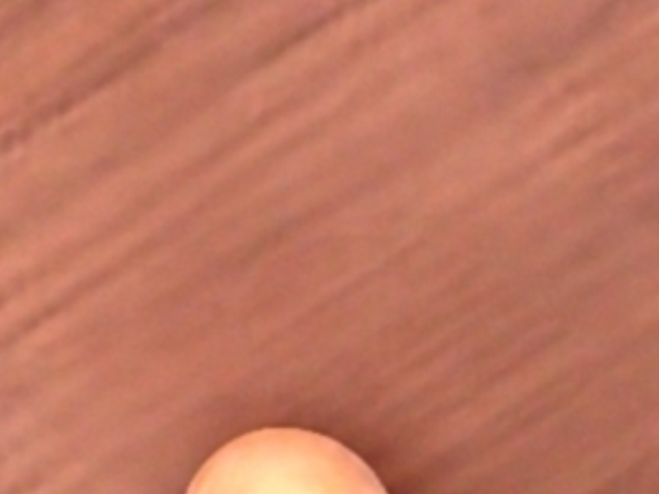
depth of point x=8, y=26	17 cm
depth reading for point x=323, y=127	17 cm
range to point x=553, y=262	18 cm
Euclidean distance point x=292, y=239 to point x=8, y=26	5 cm
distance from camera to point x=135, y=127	17 cm
